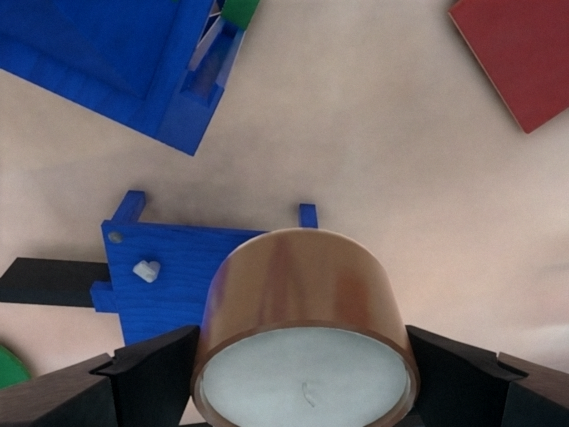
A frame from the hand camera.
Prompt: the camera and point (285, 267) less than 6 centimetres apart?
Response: Nope

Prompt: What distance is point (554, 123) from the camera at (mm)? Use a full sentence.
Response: The camera sees point (554, 123) at a depth of 158 millimetres.

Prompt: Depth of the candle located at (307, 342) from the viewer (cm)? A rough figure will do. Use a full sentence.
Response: The distance from the camera to the candle located at (307, 342) is 10 centimetres.

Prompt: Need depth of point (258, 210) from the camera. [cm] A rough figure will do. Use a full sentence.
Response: The distance between the lens and point (258, 210) is 18 centimetres.

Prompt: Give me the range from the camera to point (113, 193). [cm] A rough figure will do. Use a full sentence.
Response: In camera coordinates, point (113, 193) has a depth of 18 centimetres.

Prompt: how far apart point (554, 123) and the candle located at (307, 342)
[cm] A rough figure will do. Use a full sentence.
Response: The vector from point (554, 123) to the candle located at (307, 342) has a length of 13 centimetres.

